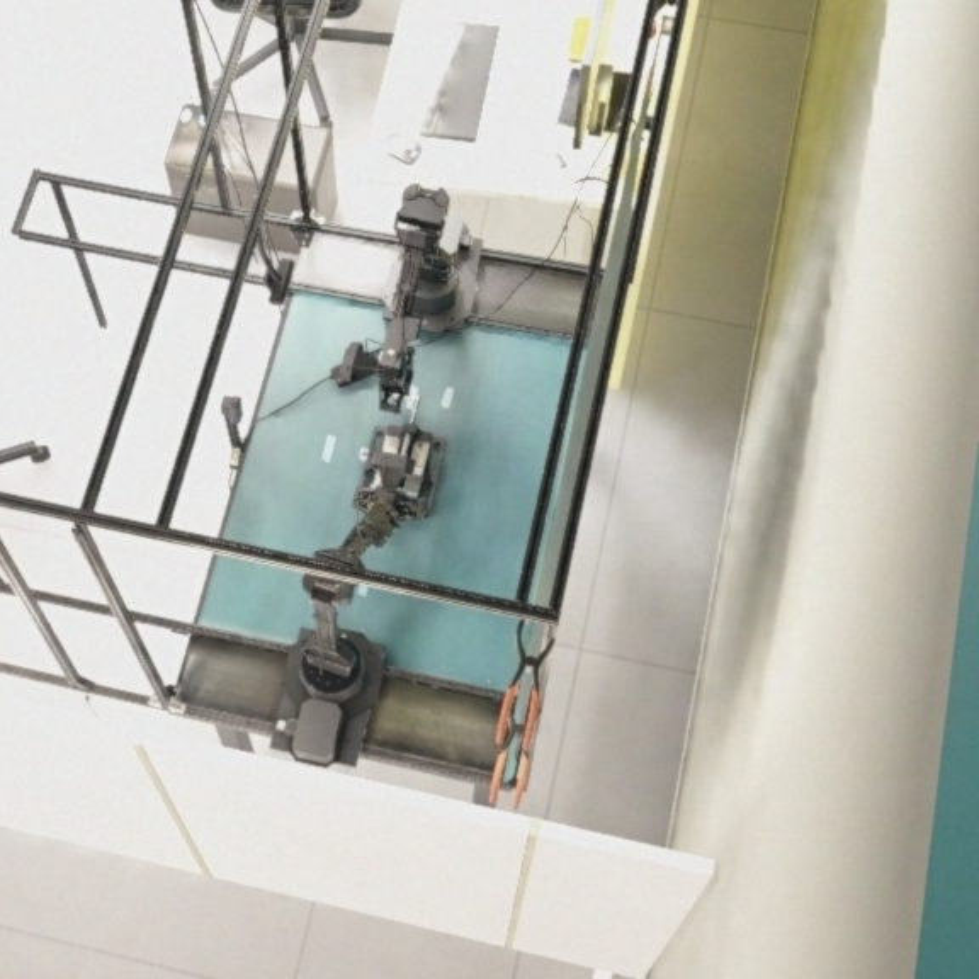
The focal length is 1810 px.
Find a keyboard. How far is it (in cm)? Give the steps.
Location: (464, 65)
Opposite edges: (436, 76), (487, 87)
Span in the image = sqrt((487 - 436)**2 + (87 - 76)**2) = 52 px
Physical span ~ 12.6 cm
Distance = focal length * physical span / span in the image = 1810 * 12.6 / 52 = 438.6 cm
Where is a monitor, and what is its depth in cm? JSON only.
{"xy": [594, 99], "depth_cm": 418.8}
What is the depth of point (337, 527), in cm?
393.3
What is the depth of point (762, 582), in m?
3.438
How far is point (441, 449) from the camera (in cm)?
398.3
